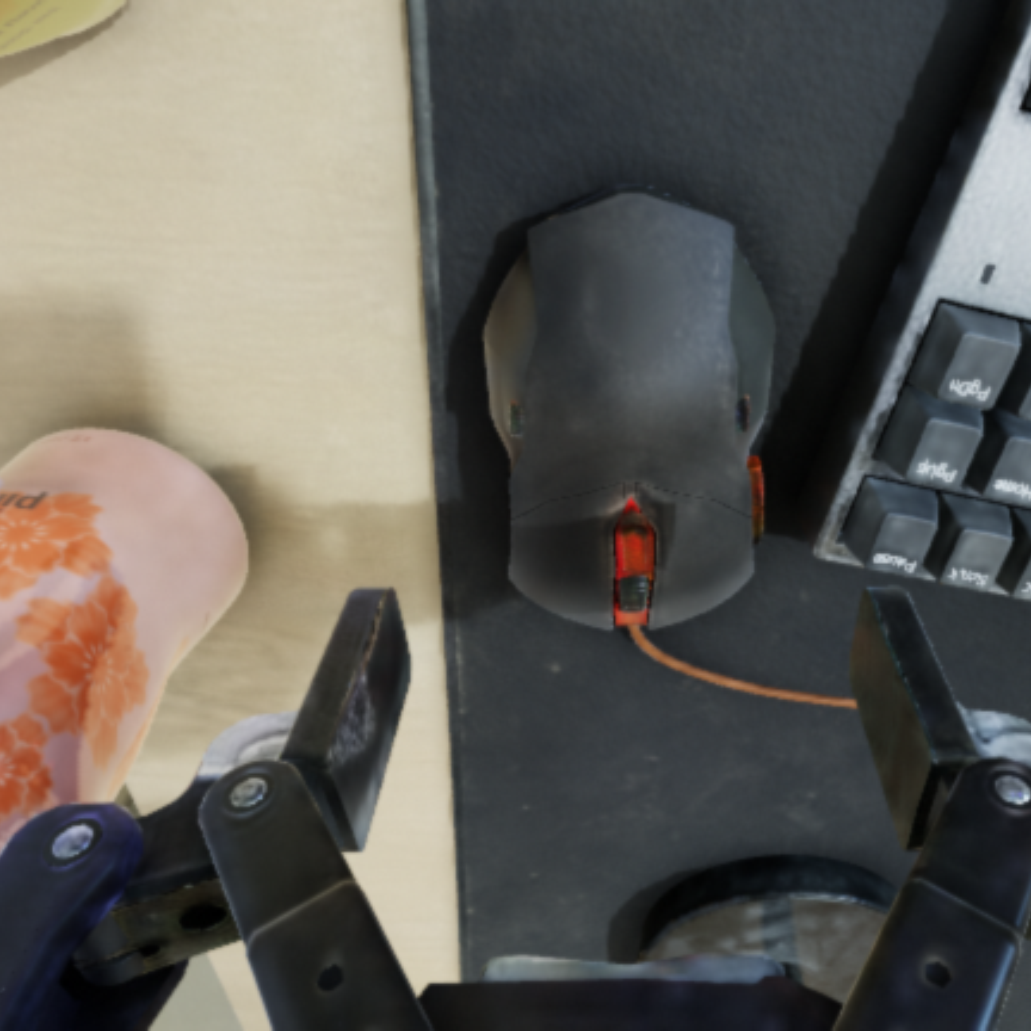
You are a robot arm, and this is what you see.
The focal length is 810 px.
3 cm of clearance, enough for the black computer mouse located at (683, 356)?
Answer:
No.
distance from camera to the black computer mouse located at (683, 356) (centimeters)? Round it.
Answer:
~17 cm.
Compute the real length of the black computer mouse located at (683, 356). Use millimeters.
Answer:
~108 mm.
